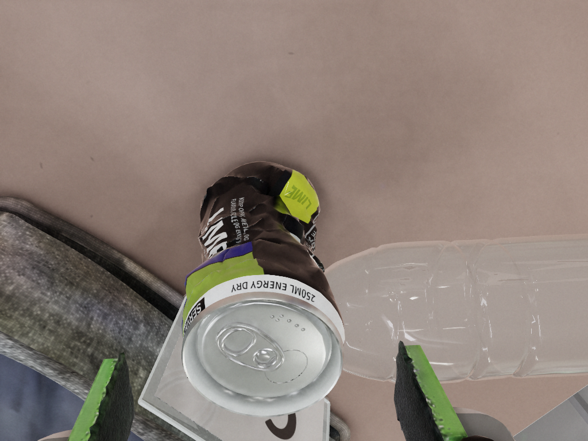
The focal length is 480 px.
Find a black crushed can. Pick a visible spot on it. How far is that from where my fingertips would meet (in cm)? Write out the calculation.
Where the fingertips would meet: pixel (267, 354), depth: about 16.0 cm
Black crushed can: pixel (283, 317), depth: about 15.8 cm
Ahead = object depth - fingertip depth = 15.8 - 16.0 = -0.2 cm
Right of the fingertips: about 0.5 cm
Down from the fingertips: about -1.3 cm
Distance = sqrt(ahead^2 + right^2 + down^2) = sqrt((-0.2)^2 + 0.5^2 + (-1.3)^2) = 1.4 cm
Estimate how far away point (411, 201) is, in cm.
28.4
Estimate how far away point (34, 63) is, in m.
0.25
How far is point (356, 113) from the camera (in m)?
0.26
